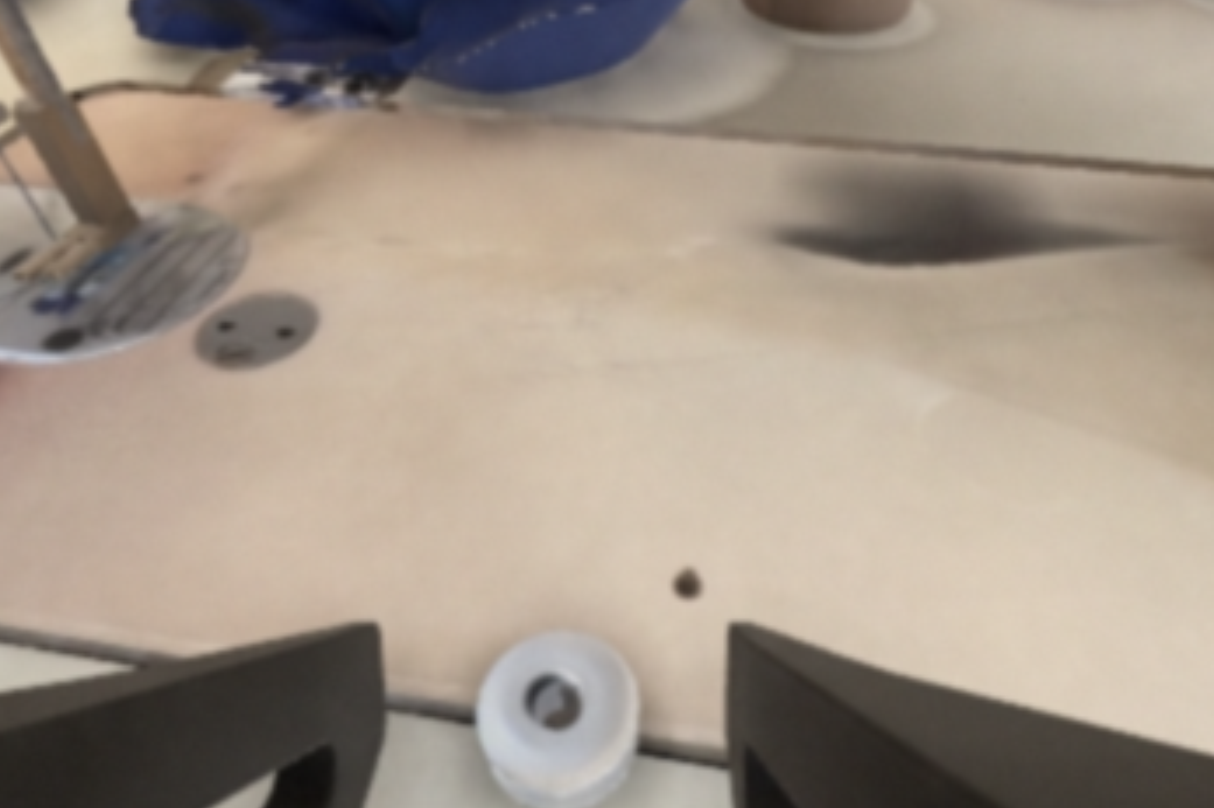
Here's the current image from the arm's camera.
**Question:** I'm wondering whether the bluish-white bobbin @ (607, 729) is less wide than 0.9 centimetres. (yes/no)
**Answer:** no

